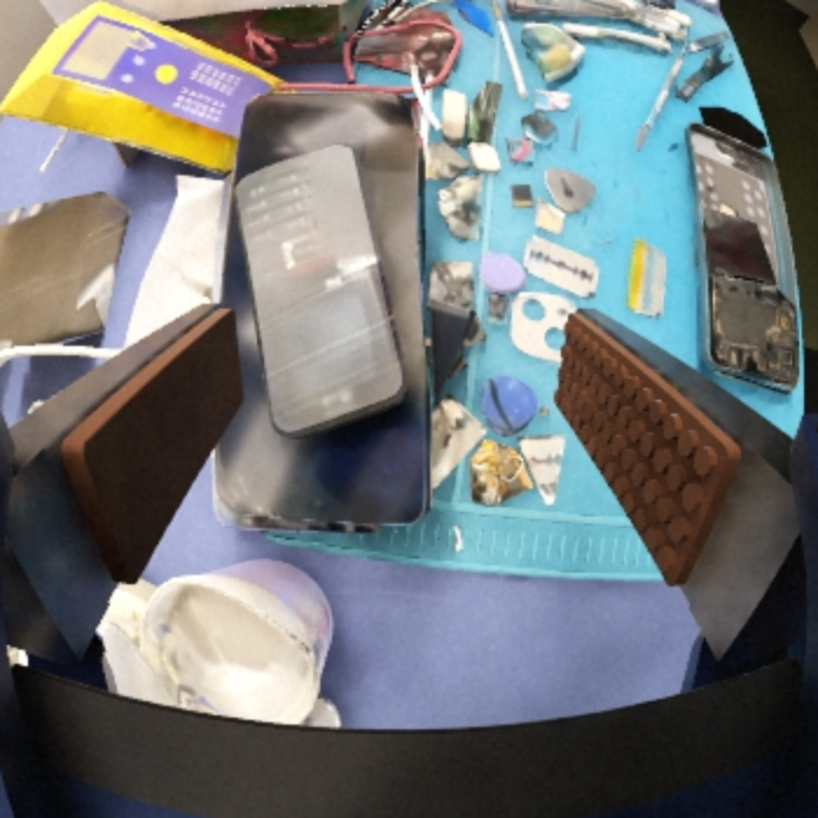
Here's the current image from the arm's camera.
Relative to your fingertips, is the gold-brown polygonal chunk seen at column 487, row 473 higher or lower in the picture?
The gold-brown polygonal chunk seen at column 487, row 473 is lower in the picture.
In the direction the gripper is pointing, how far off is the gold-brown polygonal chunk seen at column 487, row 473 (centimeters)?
The gold-brown polygonal chunk seen at column 487, row 473: 8.5 centimeters.
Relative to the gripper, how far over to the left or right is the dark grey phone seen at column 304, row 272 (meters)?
From here, 0.031 meters left.
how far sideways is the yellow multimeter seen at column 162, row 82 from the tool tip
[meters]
0.117 meters left, roughly.
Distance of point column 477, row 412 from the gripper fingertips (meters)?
0.130 meters away.
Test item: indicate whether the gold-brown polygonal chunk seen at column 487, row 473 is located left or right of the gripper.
It's right for the gold-brown polygonal chunk seen at column 487, row 473.
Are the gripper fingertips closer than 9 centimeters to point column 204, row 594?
no
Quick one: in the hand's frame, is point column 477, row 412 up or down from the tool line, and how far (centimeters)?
The up/down move of the end effector in its own frame that lines it up with point column 477, row 412 is 6.8 centimeters down.
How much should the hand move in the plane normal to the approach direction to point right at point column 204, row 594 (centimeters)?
The sideways and vertical offset from the gripper's axis to point column 204, row 594 is 7.3 centimeters left and 10.4 centimeters down.
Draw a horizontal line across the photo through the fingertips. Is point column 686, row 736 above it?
No.
